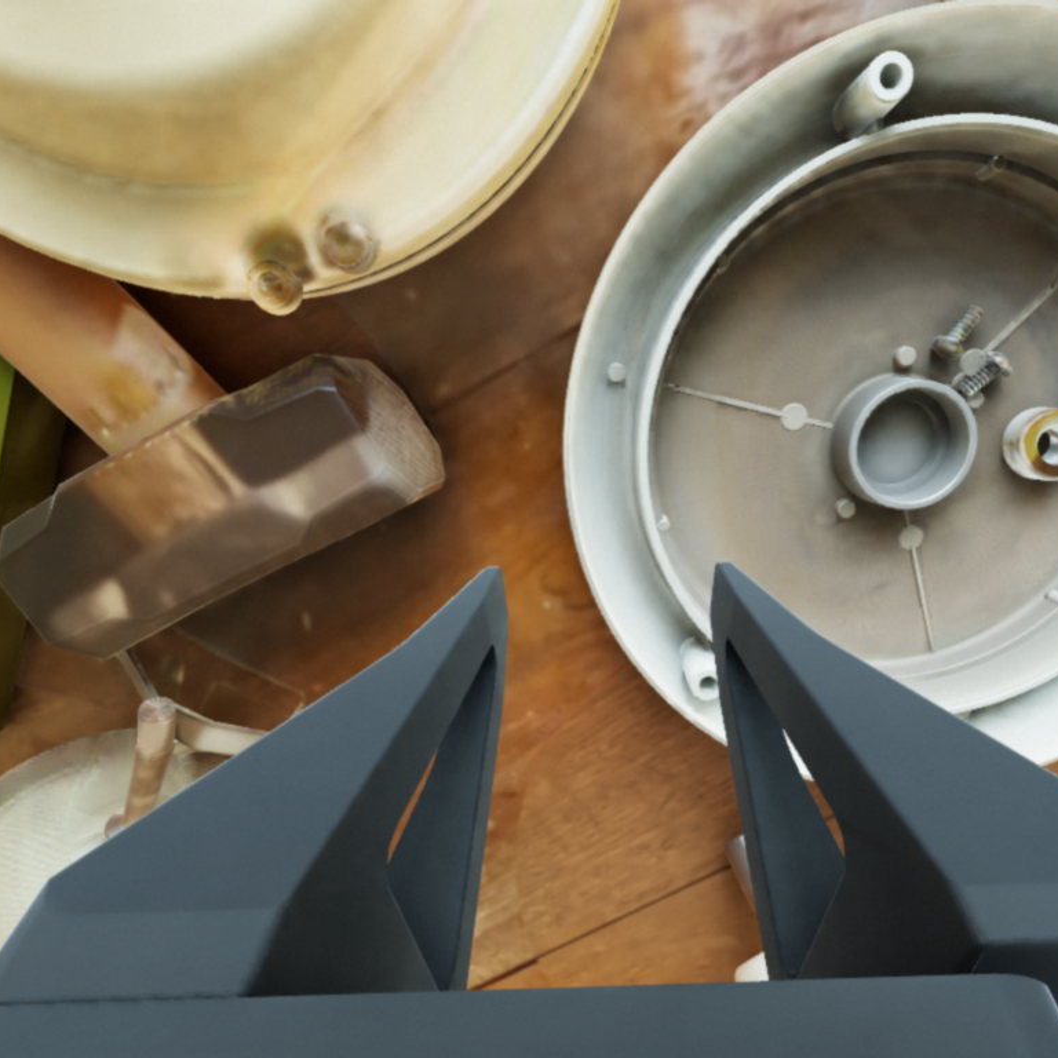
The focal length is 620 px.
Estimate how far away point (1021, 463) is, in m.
0.181
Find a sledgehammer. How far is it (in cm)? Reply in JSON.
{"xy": [267, 452], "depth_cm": 14.1}
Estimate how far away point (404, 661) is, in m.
0.076
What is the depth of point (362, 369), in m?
0.159
